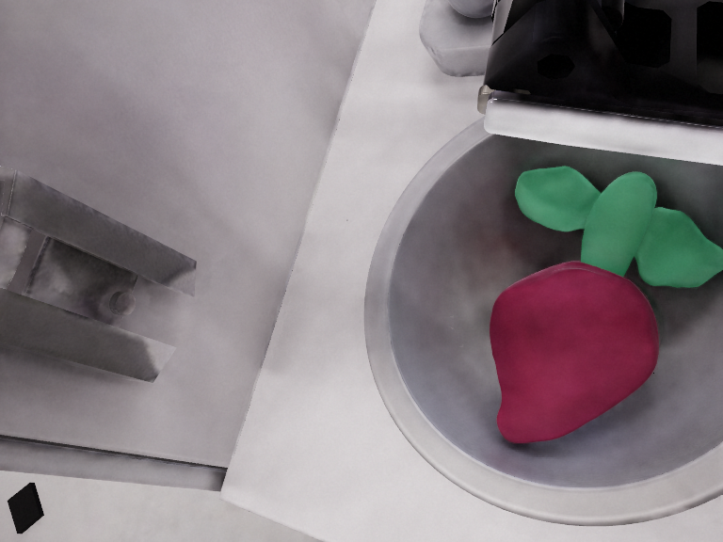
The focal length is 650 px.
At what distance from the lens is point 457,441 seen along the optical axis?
241 millimetres

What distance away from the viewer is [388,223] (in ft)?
0.92

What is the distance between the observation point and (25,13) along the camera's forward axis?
0.624 ft

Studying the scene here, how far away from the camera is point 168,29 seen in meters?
0.23

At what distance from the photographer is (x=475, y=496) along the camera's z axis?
0.735ft

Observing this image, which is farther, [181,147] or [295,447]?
[295,447]

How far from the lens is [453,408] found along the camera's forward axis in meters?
0.27

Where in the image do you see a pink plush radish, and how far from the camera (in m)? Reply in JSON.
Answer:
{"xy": [563, 352], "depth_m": 0.240}

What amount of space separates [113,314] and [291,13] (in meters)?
0.15

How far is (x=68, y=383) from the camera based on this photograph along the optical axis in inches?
8.39

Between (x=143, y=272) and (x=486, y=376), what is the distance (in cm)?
15.2

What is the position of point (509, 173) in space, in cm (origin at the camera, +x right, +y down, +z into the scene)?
(6.5, -4.3, 28.8)

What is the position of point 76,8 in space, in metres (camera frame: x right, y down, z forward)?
(-0.088, -0.081, 0.203)

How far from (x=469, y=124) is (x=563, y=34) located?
185 mm

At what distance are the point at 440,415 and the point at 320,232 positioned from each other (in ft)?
0.33

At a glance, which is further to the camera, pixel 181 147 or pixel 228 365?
pixel 228 365

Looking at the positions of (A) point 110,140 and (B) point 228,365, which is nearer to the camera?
(A) point 110,140

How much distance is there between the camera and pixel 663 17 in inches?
4.46
